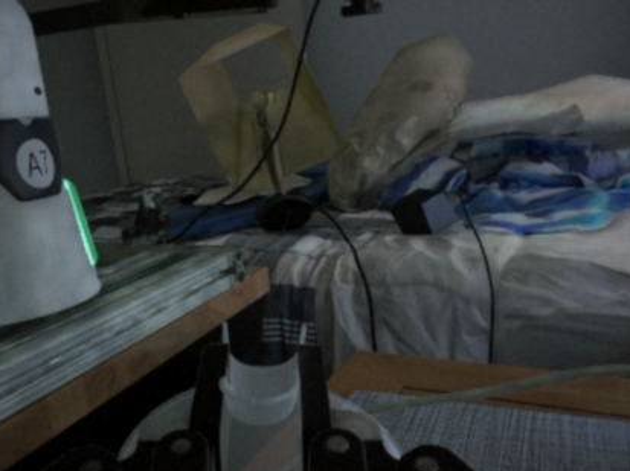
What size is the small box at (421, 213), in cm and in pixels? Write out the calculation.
Physical size ≈ 10.0 cm
Edge pixels: (399, 227), (446, 199)
Size in pixels = √((446 - 399)² + (227 - 199)²) = 55 px
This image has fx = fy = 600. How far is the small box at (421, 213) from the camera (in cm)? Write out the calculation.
Distance from the camera = focal length × physical size / size in pixels = 600 × 10.0 / 55 = 109.1 cm
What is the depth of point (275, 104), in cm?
154.3
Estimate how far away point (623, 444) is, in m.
0.466
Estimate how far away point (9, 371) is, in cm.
39.4
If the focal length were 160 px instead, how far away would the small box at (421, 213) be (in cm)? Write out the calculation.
Distance from the camera = focal length × physical size / size in pixels = 160 × 10.0 / 55 = 29.1 cm
